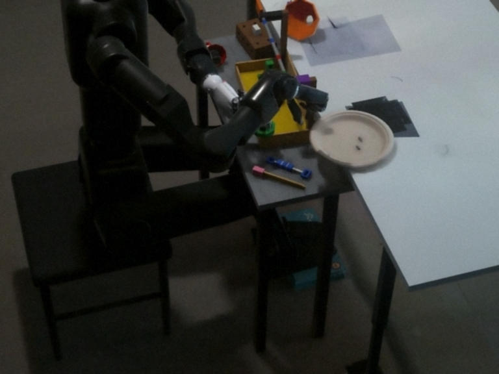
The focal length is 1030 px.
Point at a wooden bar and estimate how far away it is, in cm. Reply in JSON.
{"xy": [278, 178], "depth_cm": 270.8}
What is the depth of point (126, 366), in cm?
312.2
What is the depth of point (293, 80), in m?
2.413
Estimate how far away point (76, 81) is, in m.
2.582
